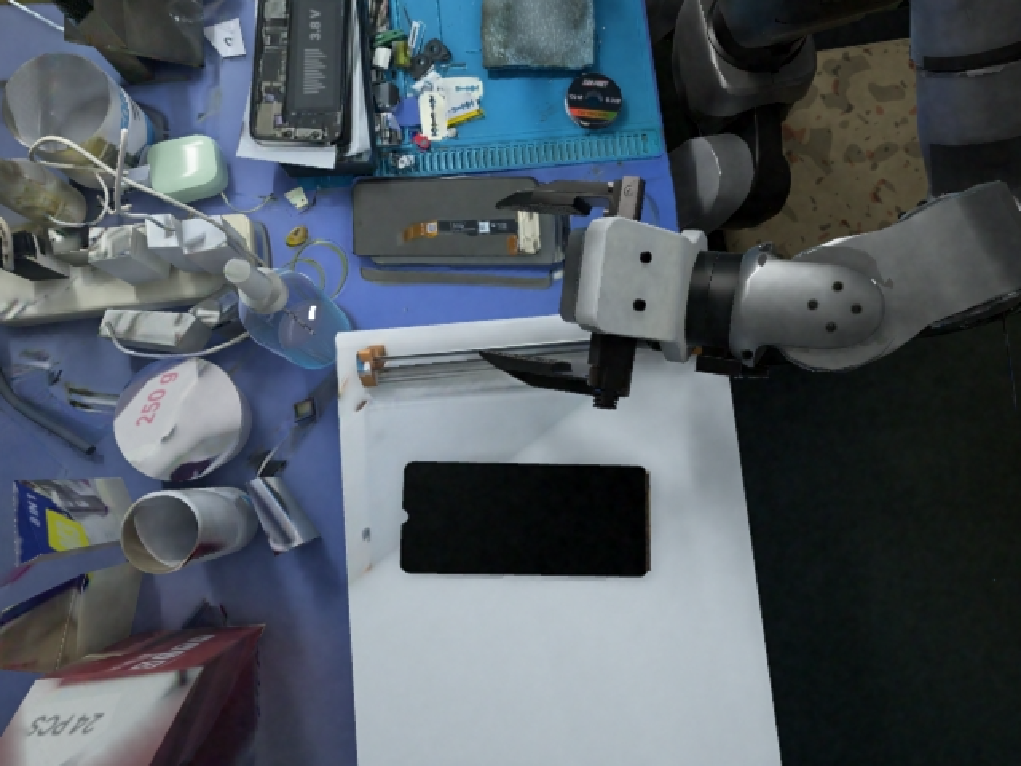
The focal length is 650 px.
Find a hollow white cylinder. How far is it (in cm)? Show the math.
Pixel: (155, 519)
Opposite edges: (176, 490), (199, 563)
Size in the image = √((199 − 176)² + (563 − 490)²) = 77 px
Physical size ≈ 5.2 cm
Depth = focal length × physical size / size in the image = 650 × 5.2 / 77 = 43.9 cm
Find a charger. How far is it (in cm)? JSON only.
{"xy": [102, 246], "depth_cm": 46.2}
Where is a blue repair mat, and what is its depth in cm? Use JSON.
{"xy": [528, 130], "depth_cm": 56.7}
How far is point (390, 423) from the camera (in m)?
0.43
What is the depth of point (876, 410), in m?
1.31
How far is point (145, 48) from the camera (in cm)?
52.8
